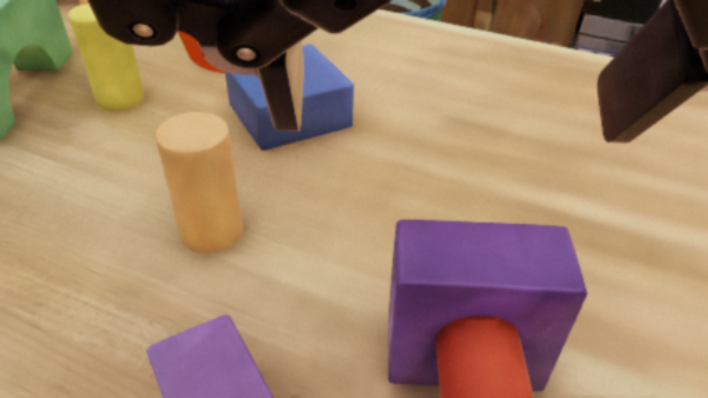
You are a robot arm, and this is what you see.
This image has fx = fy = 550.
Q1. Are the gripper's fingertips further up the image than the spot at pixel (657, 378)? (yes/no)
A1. yes

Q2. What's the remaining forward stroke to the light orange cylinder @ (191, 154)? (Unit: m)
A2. 0.107 metres

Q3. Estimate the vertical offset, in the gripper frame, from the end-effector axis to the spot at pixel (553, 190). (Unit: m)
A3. 0.049 metres up

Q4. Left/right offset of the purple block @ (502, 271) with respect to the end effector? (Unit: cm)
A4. 3.4 centimetres right

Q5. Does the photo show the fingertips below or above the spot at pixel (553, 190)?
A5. above

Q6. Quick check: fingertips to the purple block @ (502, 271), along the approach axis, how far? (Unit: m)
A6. 0.064 metres

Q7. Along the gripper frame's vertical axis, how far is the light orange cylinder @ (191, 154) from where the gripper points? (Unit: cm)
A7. 3.3 centimetres up

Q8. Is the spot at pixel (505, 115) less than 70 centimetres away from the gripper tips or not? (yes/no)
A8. yes

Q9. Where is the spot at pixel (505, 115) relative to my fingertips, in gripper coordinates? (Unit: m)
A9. 0.105 metres right, 0.130 metres up and 0.251 metres forward

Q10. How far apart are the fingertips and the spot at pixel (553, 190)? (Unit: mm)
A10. 240 millimetres

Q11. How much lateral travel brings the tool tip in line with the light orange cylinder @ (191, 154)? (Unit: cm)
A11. 10.7 centimetres left

